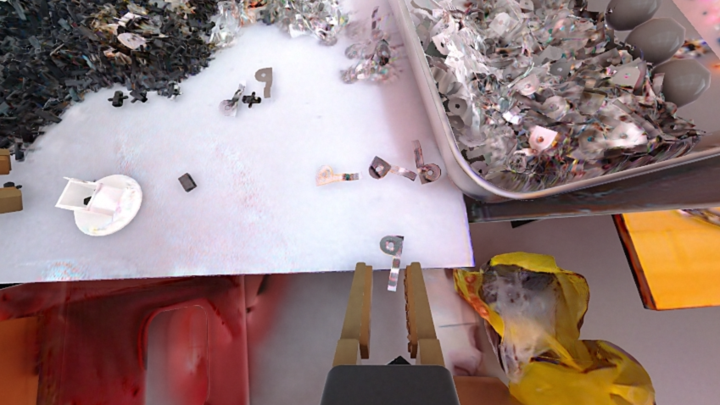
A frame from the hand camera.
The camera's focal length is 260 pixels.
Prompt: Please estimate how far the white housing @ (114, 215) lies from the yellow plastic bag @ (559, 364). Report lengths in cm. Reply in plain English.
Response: The Euclidean distance from the white housing @ (114, 215) to the yellow plastic bag @ (559, 364) measures 85.8 cm.

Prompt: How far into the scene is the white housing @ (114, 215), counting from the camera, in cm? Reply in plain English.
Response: The white housing @ (114, 215) has a depth from the camera of 14.8 cm.

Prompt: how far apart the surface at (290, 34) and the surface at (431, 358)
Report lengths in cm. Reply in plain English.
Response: The segment joining the surface at (290, 34) and the surface at (431, 358) has a length of 20.0 cm.

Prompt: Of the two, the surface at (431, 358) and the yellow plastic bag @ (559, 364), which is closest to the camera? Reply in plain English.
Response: Looking at the surface at (431, 358) and the yellow plastic bag @ (559, 364), what sits nearer the lens is the surface at (431, 358).

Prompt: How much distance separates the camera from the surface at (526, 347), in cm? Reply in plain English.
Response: Looking through the camera, the surface at (526, 347) is about 61.5 cm away.

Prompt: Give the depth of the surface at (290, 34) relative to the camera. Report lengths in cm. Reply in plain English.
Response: The surface at (290, 34) sits 17.5 cm from the camera.

